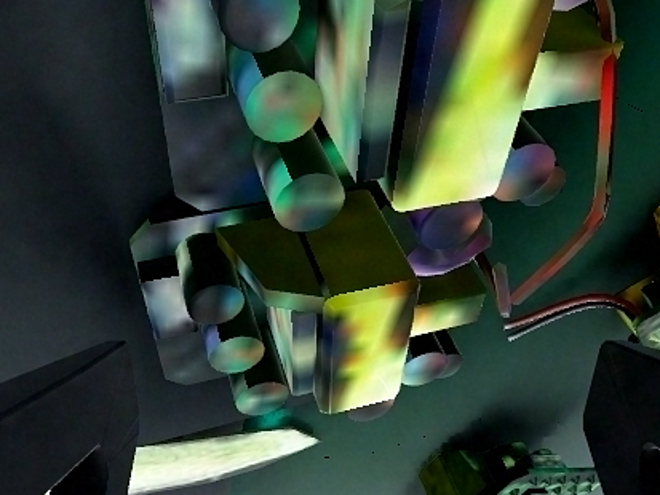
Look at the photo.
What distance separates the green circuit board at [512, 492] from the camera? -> 0.154m
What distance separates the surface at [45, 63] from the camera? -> 0.067m
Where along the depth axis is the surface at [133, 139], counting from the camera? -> 0.076m
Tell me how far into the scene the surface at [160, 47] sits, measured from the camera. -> 0.063m
